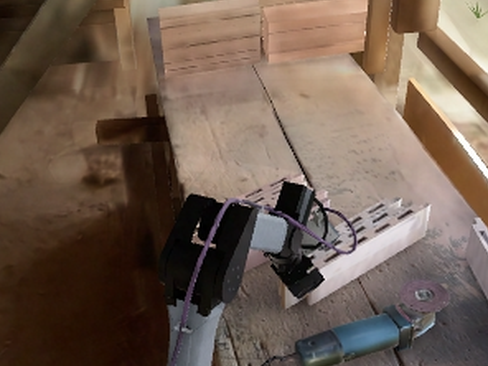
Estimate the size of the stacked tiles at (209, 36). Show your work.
Actual size: about 31.8 cm
Edge pixels: (161, 43), (260, 29)
Apparent size = sqrt((260 - 161)^2 + (43 - 29)^2) = 100 px
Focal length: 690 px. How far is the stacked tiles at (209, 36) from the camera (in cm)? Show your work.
Depth = focal length * actual size / apparent size = 690 * 31.8 / 100 = 219.4 cm
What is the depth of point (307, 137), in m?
1.834
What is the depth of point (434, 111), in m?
2.440
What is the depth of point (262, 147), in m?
1.813
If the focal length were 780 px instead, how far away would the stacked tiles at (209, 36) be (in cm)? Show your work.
Depth = focal length * actual size / apparent size = 780 * 31.8 / 100 = 248.0 cm
